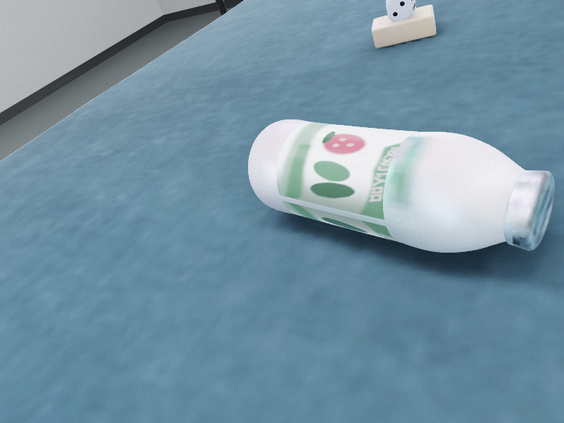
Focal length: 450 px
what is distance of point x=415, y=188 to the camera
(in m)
0.133
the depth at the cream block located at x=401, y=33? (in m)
0.313
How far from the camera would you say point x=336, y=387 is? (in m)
0.130
